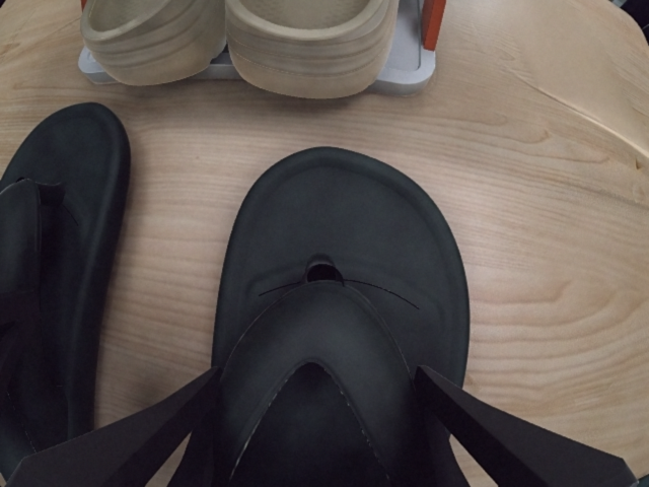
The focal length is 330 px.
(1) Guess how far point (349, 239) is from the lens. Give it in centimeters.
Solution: approximately 14.1 cm
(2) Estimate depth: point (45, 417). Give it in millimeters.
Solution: approximately 99 mm
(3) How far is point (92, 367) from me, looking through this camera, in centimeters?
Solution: approximately 13.5 cm
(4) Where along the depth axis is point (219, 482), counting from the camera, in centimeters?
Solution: approximately 8.5 cm
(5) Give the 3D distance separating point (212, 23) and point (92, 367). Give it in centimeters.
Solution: approximately 19.1 cm
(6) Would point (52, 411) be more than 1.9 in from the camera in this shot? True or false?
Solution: true
